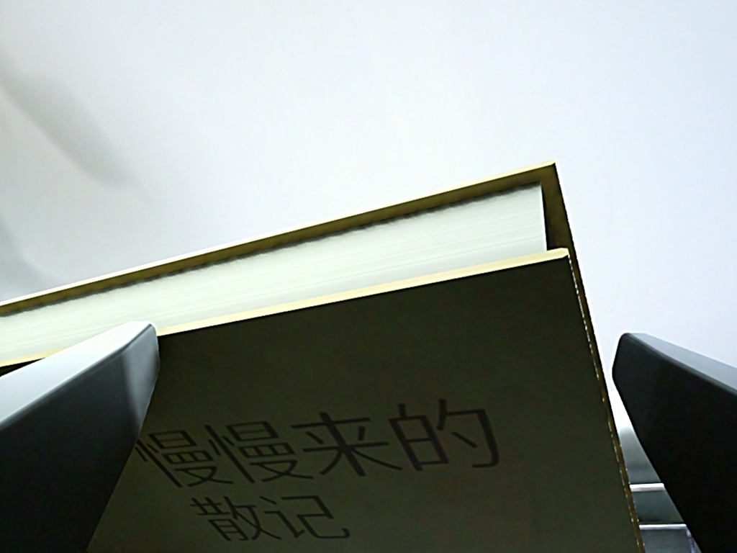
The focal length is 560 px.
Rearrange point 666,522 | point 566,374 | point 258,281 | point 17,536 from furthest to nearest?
1. point 666,522
2. point 258,281
3. point 566,374
4. point 17,536

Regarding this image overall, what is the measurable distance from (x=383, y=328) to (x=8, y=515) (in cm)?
5.6

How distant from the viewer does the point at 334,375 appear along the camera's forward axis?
10.4cm

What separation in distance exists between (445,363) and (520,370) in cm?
1.2

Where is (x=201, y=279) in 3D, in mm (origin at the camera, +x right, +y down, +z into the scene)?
(-37, 1, 126)

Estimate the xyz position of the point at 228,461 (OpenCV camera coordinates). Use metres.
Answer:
(-0.032, 0.042, 0.129)

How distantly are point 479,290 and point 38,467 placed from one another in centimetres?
6.4

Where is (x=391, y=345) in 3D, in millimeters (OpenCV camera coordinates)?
(4, 12, 96)

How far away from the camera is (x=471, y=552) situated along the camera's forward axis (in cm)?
13.3

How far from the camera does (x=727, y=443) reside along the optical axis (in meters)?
0.083

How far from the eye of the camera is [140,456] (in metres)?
0.136

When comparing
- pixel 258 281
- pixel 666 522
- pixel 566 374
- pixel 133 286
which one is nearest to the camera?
pixel 566 374

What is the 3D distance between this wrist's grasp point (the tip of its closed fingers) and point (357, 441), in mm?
20

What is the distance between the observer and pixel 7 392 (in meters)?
0.071

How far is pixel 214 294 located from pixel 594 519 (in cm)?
9.1

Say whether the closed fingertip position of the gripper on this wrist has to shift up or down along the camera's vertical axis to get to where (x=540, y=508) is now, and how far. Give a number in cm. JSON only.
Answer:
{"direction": "down", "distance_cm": 3.3}

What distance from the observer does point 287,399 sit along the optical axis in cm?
11.1

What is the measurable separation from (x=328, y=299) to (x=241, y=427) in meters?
0.043

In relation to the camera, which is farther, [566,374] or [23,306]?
[23,306]

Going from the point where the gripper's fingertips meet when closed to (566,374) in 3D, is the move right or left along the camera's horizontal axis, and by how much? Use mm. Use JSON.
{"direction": "right", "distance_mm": 28}

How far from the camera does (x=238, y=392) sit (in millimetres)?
113

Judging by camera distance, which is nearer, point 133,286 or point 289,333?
point 289,333

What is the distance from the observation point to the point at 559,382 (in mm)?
94

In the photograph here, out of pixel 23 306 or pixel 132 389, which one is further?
pixel 23 306

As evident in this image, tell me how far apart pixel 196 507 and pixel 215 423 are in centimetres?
4.0

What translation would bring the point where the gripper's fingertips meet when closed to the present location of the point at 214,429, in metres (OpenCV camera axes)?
(-0.037, 0.018, 0.012)

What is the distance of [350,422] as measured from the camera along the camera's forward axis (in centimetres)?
11.1
